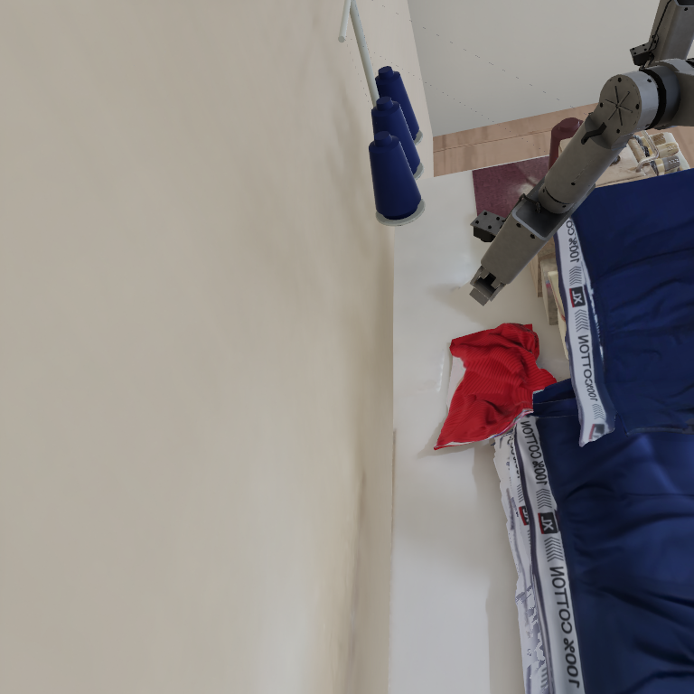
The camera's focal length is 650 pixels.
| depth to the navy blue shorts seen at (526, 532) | 30 inches |
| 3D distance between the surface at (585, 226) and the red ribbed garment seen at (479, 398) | 11 inches |
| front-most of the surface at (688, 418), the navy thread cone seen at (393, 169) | the surface at (688, 418) |
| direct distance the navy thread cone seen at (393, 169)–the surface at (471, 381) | 13 inches |
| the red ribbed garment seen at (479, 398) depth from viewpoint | 36 inches |
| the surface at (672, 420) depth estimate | 31 inches |
